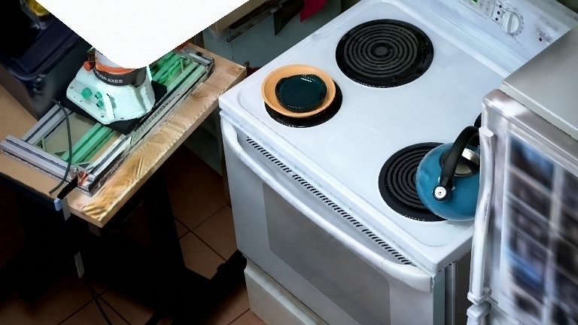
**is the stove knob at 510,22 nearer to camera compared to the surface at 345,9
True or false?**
True

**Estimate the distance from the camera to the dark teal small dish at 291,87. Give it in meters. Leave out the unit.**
4.14

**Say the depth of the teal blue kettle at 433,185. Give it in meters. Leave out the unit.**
3.78

